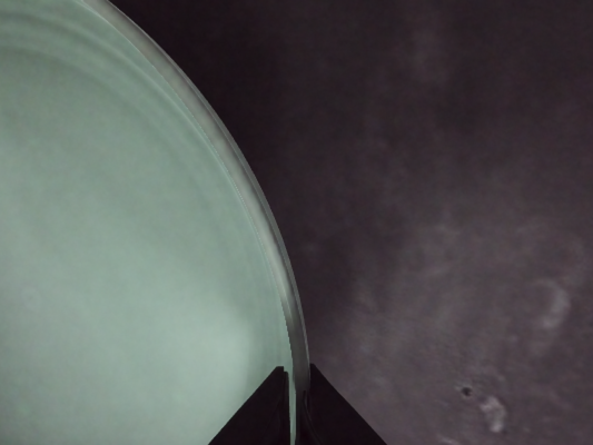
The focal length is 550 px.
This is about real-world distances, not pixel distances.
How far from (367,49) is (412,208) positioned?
4.7 centimetres

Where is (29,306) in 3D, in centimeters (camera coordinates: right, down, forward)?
(-8.2, 2.6, 16.9)

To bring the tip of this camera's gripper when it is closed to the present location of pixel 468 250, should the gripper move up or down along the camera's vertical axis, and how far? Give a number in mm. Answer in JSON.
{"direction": "up", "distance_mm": 30}

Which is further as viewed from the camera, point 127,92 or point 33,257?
point 33,257

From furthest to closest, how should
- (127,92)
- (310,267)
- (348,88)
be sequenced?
(310,267) > (348,88) > (127,92)

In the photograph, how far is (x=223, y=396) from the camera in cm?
15.1

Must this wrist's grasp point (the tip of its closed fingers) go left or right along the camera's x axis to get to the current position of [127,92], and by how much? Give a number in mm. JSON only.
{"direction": "left", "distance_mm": 42}

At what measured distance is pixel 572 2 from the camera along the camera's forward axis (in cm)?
13.4

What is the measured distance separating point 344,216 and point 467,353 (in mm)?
57

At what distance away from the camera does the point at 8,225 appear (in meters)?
0.163

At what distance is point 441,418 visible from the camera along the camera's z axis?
18.0 centimetres

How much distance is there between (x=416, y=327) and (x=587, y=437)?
5.9cm

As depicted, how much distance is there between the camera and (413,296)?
17.1 centimetres

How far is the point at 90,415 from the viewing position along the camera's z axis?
0.566ft

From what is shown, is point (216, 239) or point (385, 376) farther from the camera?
point (385, 376)

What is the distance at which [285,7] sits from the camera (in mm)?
159

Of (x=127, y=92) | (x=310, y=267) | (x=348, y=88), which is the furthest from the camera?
(x=310, y=267)

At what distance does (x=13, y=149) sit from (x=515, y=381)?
0.531 feet

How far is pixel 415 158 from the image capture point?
0.519 ft

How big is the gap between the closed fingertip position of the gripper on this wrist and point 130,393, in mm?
64

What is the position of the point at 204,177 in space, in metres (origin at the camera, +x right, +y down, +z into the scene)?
(-0.022, -0.011, 0.134)

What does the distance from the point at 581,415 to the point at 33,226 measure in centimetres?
17.0

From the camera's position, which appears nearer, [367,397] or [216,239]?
[216,239]

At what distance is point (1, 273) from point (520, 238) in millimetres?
155

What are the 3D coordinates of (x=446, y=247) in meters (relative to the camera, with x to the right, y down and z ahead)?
(0.044, 0.007, 0.163)

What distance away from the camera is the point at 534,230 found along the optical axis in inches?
6.00

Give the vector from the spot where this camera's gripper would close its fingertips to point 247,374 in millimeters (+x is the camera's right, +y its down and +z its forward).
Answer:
(-13, 2, 20)
